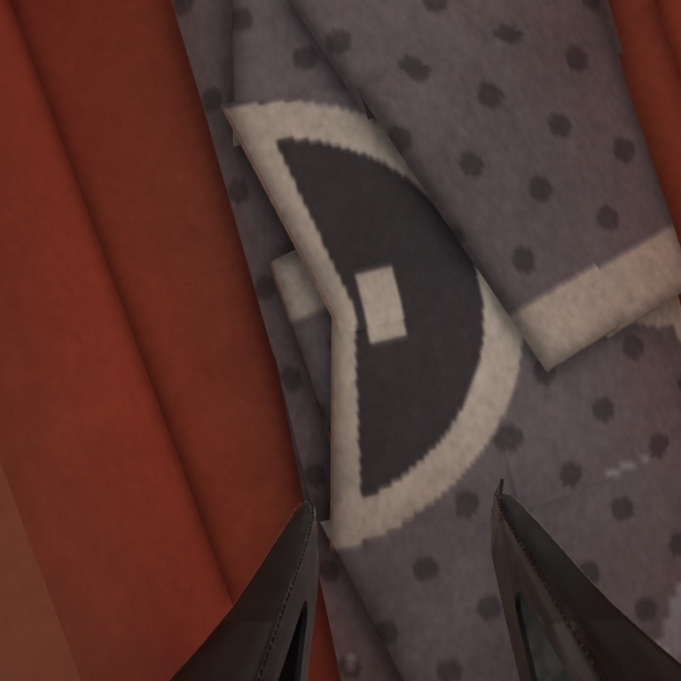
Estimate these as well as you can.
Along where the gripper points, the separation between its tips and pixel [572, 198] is three inches.
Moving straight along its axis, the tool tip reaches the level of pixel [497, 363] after two inches.
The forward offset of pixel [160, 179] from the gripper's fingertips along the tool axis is four inches.
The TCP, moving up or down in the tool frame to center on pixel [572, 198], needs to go two inches up.
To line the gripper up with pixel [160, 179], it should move four inches to the left and two inches up.
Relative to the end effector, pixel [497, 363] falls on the right.
